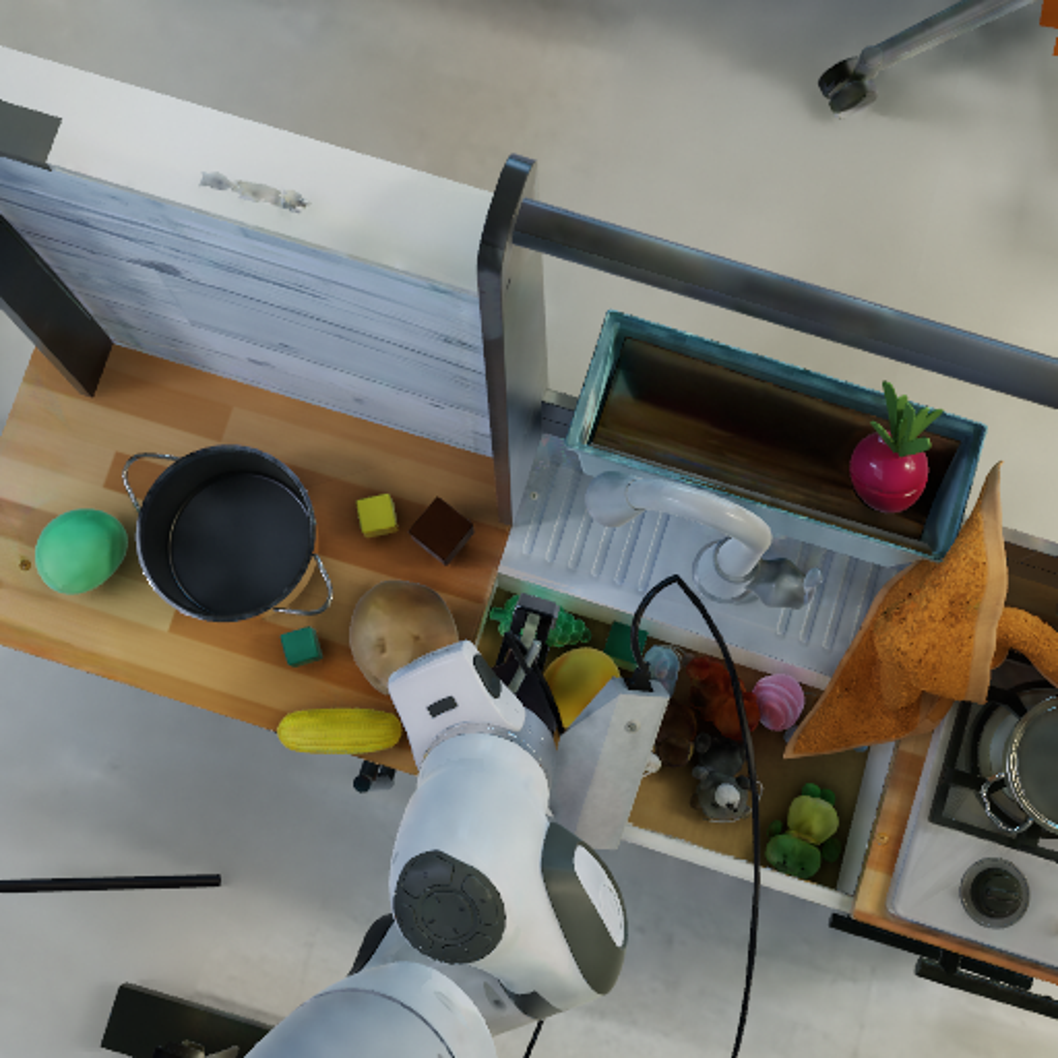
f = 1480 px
1. the black pot at (207, 523), width
I need it in millimeters. Answer in JSON.
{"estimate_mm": 129}
2. What gripper opening do I need for the pink toy at (775, 699), in millimeters? Answer in JSON.
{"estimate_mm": 37}
3. Tell me how far into the scene the orange towel at (897, 647) sits, measured from the camera. I need it in millimeters. Answer in JSON.
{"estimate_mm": 948}
4. open gripper how much for the yellow toy at (364, 722), in millimeters? Answer in JSON.
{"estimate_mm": 33}
5. How long is the yellow toy at (364, 722), measured along its longest visible side, in millimeters? Answer in JSON.
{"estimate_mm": 90}
